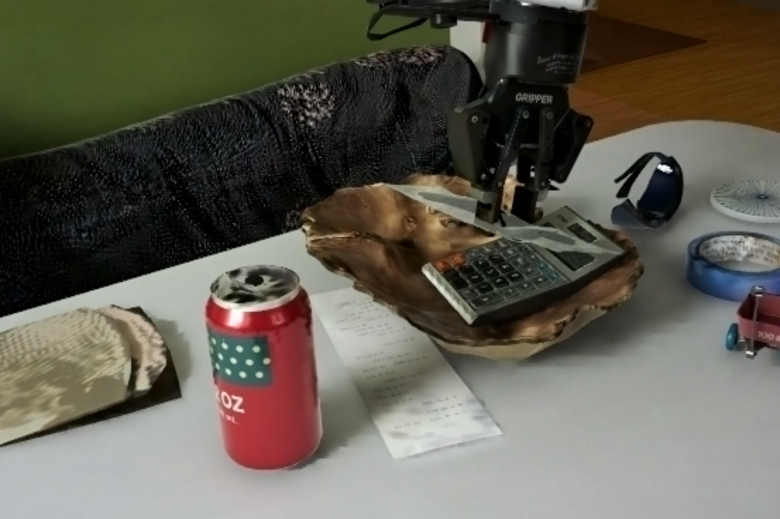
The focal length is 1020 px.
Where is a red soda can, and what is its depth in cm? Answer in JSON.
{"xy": [279, 368], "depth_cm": 62.1}
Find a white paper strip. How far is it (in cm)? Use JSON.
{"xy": [401, 370], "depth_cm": 76.5}
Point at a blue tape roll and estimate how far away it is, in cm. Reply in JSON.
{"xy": [703, 277], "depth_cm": 86.1}
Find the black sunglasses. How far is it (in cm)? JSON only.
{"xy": [646, 209], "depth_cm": 101.1}
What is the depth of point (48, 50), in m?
1.380
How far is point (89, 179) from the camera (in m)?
1.300
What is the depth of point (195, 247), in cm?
137.0
